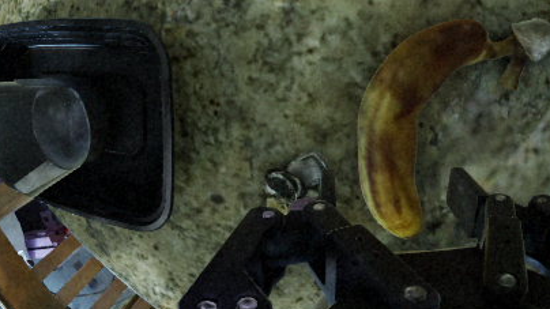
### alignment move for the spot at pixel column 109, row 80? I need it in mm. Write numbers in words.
Two hundred eight millimetres left, then forty-seven millimetres up.

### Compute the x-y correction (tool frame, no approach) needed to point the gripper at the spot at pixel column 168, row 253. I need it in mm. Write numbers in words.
One hundred seventy-six millimetres left, then one hundred eight millimetres down.

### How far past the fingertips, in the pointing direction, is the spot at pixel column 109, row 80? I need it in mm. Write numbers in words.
Sixty-three millimetres.

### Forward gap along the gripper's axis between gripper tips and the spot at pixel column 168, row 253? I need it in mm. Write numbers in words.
Fifty-eight millimetres.

